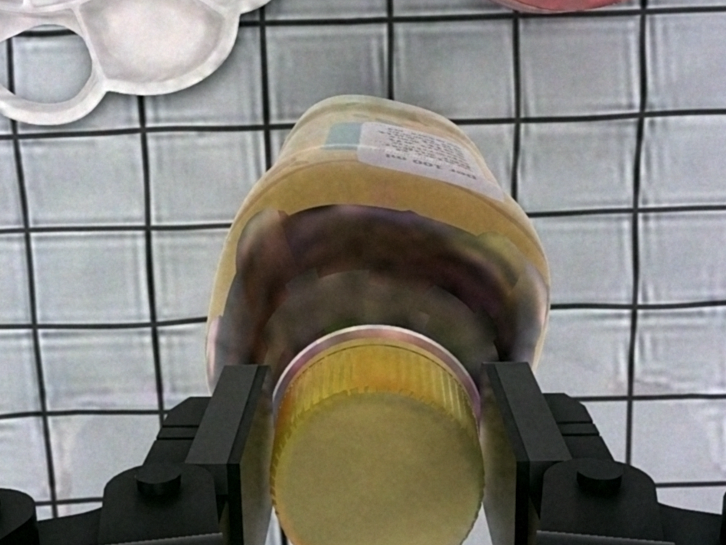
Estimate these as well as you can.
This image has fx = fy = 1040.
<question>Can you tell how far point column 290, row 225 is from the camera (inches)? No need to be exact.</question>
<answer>7 in.</answer>
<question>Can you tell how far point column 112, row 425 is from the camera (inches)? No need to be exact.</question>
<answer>17 in.</answer>
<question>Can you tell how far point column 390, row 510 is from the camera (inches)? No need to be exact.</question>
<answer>6 in.</answer>
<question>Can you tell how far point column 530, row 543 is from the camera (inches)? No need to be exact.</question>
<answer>5 in.</answer>
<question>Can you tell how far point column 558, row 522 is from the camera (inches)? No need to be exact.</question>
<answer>4 in.</answer>
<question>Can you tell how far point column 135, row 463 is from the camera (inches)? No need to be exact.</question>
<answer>17 in.</answer>
